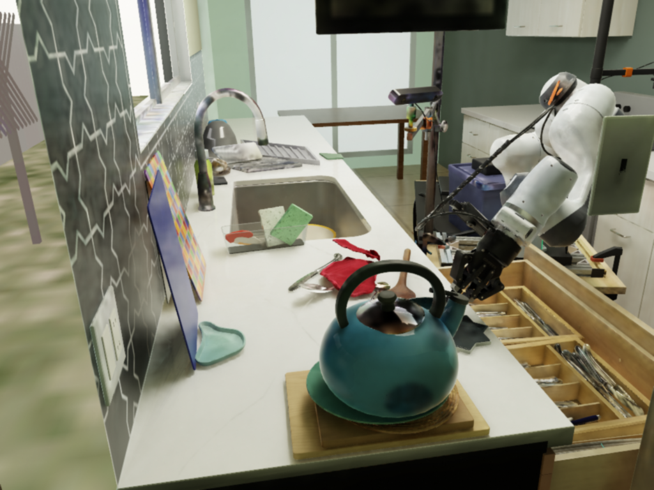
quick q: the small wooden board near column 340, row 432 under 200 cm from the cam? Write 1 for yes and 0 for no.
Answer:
1
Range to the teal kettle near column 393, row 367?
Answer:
74.2 cm.
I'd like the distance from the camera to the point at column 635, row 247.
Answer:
236.4 cm.
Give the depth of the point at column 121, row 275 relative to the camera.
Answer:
84.7 cm.
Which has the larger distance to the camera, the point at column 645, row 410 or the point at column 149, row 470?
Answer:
The point at column 645, row 410.
